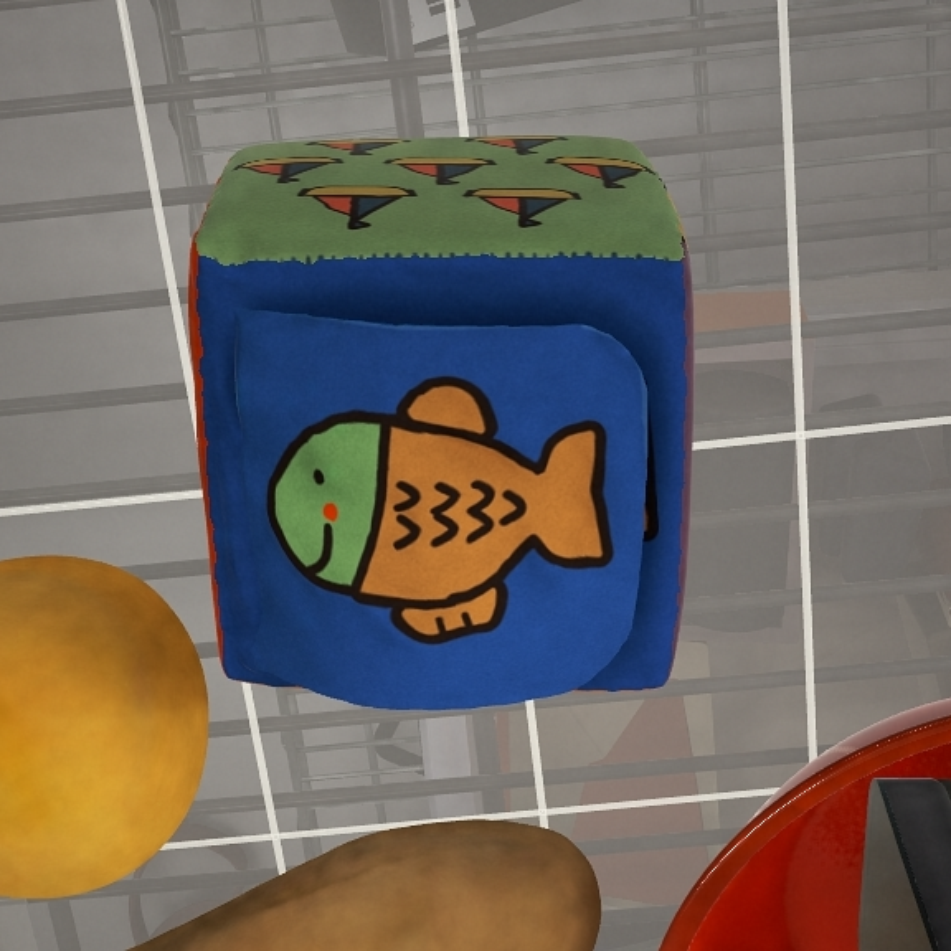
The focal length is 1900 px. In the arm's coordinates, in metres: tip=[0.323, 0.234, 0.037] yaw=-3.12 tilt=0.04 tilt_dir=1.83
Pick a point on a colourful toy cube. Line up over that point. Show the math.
Colourful toy cube: at (364, 369)
Spot straight below the gripper: (434, 395)
Error right in the image ≈ -0.011 m
Error up in the image ≈ 0.003 m
Image right, in the arm's axes = (cos(yaw), sin(yaw)) = (cos(-3.12), sin(-3.12)) = (-1.000, -0.022)
Image up, in the arm's axes = (-sin(yaw), cos(yaw)) = (0.022, -1.000)
Move = error right * image right + error up * image up = -0.011 * (-1.000, -0.022) + 0.003 * (0.022, -1.000) = (0.011, -0.003) m
Goal = tip + move = (0.323, 0.234) + (0.011, -0.003) = (0.334, 0.231) m
Distance to move = sqrt(0.011^2 + (-0.003)^2) = 0.011 m
Lined up before the move (within 0.02 m)? 0.011 < 0.02, so yes
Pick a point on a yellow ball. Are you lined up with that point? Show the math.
Yellow ball: at (4, 715)
Spot straight below the gripper: (434, 395)
Error right in the image ≈ -0.080 m
Error up in the image ≈ -0.075 m
Image right, in the arm's axes = (cos(yaw), sin(yaw)) = (cos(-3.12), sin(-3.12)) = (-1.000, -0.022)
Image up, in the arm's axes = (-sin(yaw), cos(yaw)) = (0.022, -1.000)
Move = error right * image right + error up * image up = -0.080 * (-1.000, -0.022) + (-0.075) * (0.022, -1.000) = (0.078, 0.077) m
Goal = tip + move = (0.323, 0.234) + (0.078, 0.077) = (0.401, 0.311) m
Distance to move = sqrt(0.078^2 + 0.077^2) = 0.110 m
Lined up (within 0.02 m)? 0.110 >= 0.02, so no
